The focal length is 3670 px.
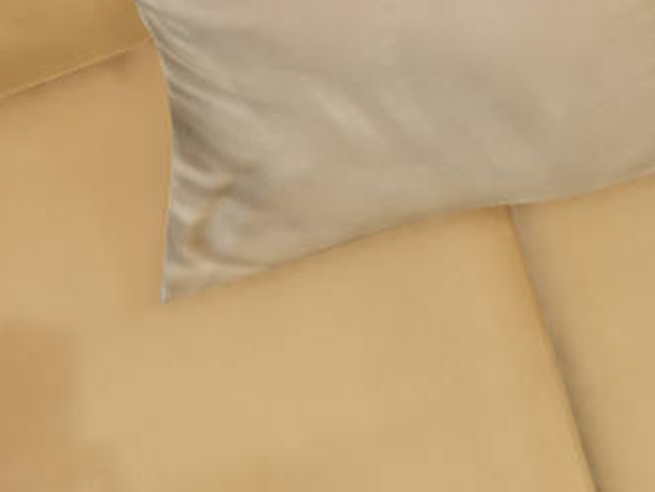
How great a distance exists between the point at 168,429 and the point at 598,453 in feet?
0.952

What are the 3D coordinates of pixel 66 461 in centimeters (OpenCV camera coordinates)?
(-17.6, 14.5, 249.5)

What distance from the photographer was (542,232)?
2458 mm

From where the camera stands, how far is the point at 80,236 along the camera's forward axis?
2.497 metres

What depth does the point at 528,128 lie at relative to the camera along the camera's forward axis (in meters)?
2.284

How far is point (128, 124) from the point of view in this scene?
249.7cm

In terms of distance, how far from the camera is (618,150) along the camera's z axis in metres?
2.319

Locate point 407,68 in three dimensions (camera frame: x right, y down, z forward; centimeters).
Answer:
(4.9, -10.9, 225.2)

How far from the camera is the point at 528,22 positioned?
2197 mm

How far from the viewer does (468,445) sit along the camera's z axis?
96.43 inches

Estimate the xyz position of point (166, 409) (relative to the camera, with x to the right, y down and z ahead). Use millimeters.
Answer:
(-109, 110, 2486)

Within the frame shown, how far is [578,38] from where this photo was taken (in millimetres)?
2204

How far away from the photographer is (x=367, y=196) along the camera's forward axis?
7.784 feet
